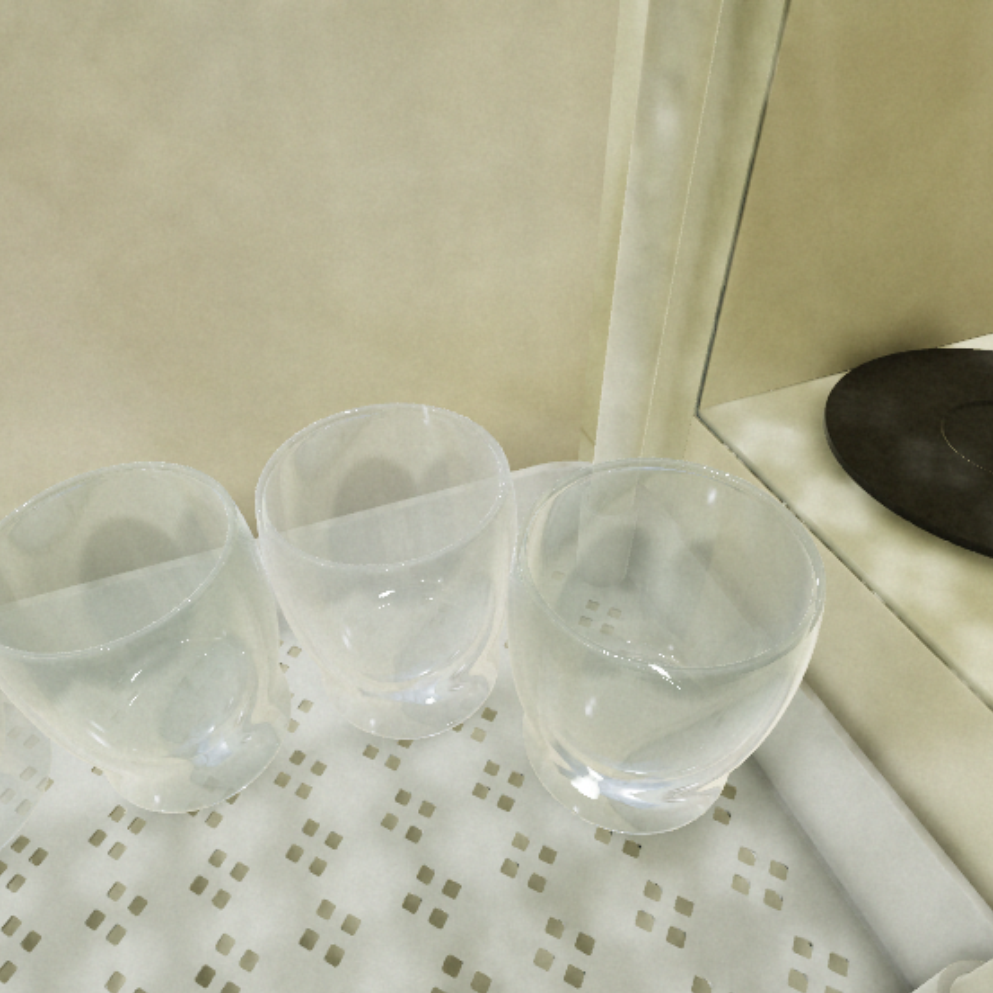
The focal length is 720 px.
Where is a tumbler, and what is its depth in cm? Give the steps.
Pixel: (56, 600)
Endpoints: (59, 483), (219, 802)
Size in pixels = √((219 − 59)² + (802 − 483)²) = 357 px
Real size ≈ 10.1 cm
Depth = focal length × real size / size in pixels = 720 × 10.1 / 357 = 20.4 cm
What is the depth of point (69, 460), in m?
0.24
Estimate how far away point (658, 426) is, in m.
0.23
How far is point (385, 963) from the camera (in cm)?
18.3
